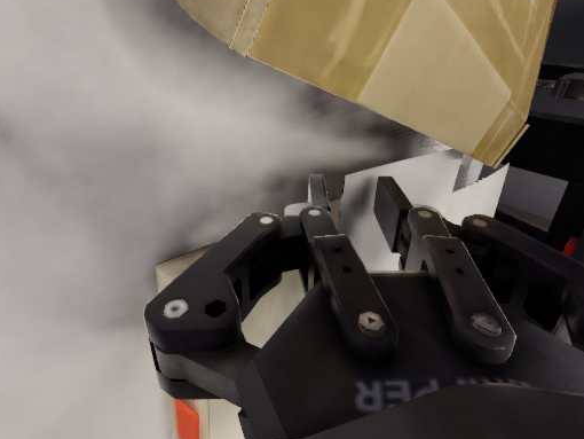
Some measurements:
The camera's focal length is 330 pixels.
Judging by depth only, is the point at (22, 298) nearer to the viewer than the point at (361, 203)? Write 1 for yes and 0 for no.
1

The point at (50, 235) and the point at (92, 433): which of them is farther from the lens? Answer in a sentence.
I think the point at (92, 433).

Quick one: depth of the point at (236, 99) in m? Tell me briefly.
0.147 m from the camera.

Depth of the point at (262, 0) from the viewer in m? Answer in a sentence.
I'd estimate 0.075 m.

